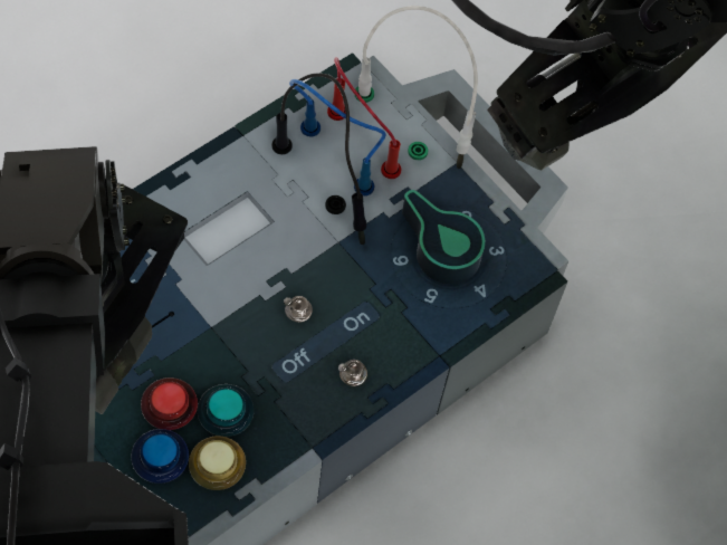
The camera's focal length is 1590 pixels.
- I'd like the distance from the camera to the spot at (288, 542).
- around 100.3 centimeters
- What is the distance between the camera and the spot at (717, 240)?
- around 112.9 centimeters
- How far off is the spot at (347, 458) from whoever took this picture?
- around 97.9 centimeters
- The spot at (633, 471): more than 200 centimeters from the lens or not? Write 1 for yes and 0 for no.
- 0
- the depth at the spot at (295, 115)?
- around 105.8 centimeters
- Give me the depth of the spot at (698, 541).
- around 102.1 centimeters
